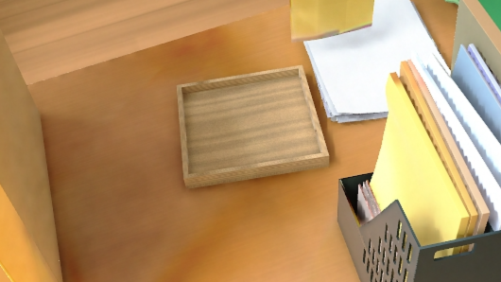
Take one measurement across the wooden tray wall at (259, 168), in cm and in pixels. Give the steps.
Real size ~ 21.4 cm
Opposite edges: (189, 179), (324, 158)
Apparent size = sqrt((324 - 189)**2 + (179 - 158)**2) = 137 px
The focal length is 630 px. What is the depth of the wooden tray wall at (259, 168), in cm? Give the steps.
Distance from the camera = focal length * real size / apparent size = 630 * 21.4 / 137 = 98.4 cm
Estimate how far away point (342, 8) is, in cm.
106.8
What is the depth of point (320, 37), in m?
1.104
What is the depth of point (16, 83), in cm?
102.1
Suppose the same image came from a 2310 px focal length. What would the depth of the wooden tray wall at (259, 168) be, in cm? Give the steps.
Distance from the camera = focal length * real size / apparent size = 2310 * 21.4 / 137 = 360.8 cm
